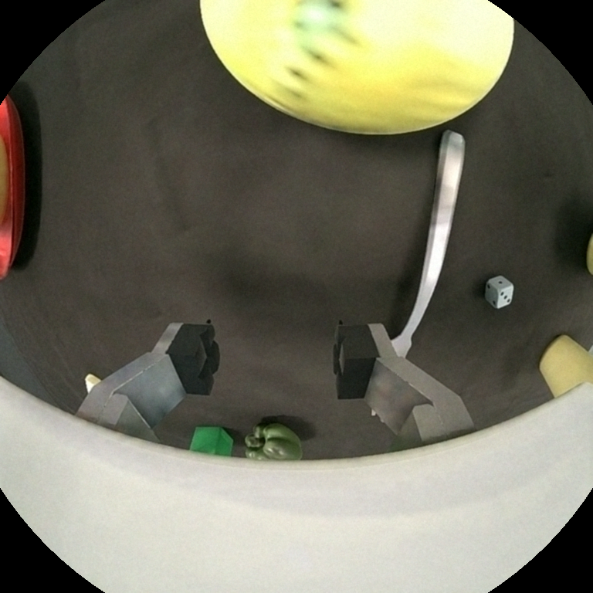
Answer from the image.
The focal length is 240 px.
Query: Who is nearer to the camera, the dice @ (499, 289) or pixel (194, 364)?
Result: Pixel (194, 364), by the look of it.
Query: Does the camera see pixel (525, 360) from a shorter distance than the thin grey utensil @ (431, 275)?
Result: no
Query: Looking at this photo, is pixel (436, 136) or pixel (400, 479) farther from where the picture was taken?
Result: pixel (436, 136)
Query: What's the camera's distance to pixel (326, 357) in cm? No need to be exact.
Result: Depth: 16 cm.
